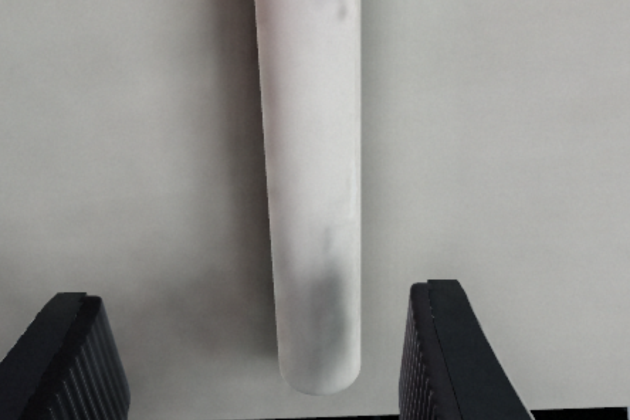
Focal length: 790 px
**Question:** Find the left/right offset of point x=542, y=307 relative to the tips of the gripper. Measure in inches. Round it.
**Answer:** My estimate is 2 inches right.

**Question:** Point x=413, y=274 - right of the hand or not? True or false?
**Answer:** True.

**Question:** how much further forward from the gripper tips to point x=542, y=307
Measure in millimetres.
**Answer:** Around 22 millimetres to go.

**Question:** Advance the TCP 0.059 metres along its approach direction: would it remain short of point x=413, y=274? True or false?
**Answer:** False.

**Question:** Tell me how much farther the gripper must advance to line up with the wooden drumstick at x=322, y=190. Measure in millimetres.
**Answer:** Around 19 millimetres forward.

